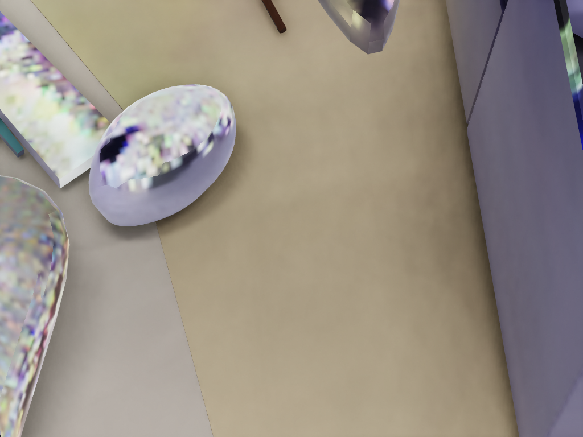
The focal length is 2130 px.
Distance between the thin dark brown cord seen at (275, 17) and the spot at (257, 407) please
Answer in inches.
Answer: 5.3 inches
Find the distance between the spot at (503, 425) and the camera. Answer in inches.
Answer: 25.8 inches
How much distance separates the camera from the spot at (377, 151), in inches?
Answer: 27.2 inches
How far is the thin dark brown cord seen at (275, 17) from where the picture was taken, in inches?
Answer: 27.7 inches
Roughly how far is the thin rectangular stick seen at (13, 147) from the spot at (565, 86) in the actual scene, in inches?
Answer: 7.9 inches
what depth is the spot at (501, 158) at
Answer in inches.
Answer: 25.3 inches
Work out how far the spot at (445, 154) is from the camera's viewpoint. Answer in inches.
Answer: 27.2 inches
